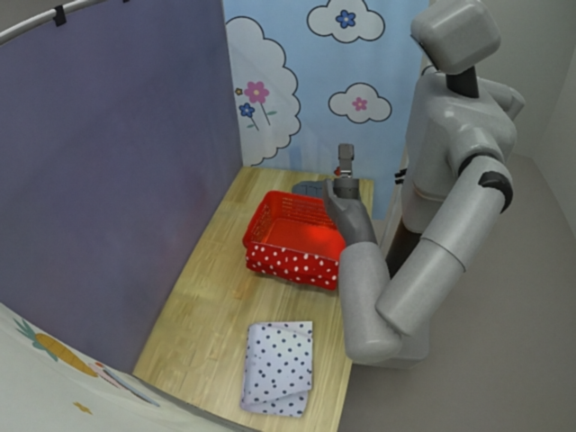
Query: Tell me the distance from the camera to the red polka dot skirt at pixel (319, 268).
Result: Estimated at 74.5 cm.
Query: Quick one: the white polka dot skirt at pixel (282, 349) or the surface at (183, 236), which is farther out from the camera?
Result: The surface at (183, 236), I'd say.
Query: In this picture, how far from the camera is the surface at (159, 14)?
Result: 52.4 cm, roughly.
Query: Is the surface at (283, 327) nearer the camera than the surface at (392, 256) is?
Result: yes
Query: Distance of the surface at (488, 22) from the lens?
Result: Close to 28.7 cm.
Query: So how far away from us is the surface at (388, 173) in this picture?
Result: The camera is 112.4 cm from the surface at (388, 173).
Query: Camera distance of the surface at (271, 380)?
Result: I'd say 62.4 cm.
